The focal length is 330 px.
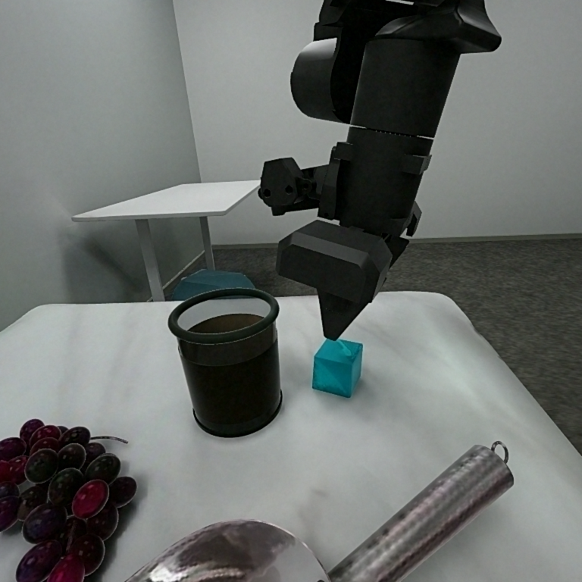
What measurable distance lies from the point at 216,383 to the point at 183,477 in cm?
7.2

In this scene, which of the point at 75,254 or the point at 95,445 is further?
the point at 75,254

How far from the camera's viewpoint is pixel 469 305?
6.545 feet

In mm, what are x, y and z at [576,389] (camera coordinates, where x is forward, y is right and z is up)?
(1302, 1134, -390)

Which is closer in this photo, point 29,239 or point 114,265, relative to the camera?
point 29,239

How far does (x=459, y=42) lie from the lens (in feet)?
0.549

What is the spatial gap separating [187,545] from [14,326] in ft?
1.615

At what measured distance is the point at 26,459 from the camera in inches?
9.29

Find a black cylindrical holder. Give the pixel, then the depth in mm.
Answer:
(231, 376), 248 mm

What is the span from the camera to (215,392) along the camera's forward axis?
25.5 centimetres

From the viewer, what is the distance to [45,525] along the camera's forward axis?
0.189m

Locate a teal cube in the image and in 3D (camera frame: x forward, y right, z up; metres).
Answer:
[342,378], at (0.302, 0.047, -0.081)

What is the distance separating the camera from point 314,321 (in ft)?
1.471

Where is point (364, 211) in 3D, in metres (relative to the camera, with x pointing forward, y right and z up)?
(0.223, 0.050, 0.054)

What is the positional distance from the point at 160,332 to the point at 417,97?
396 mm

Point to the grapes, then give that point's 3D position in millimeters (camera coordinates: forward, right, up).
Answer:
(88, 485), at (198, -122, -117)

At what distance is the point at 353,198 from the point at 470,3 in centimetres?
11.2

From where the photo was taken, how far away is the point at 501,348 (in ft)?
5.184

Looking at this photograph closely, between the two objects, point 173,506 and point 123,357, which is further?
point 123,357

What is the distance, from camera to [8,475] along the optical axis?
0.225m
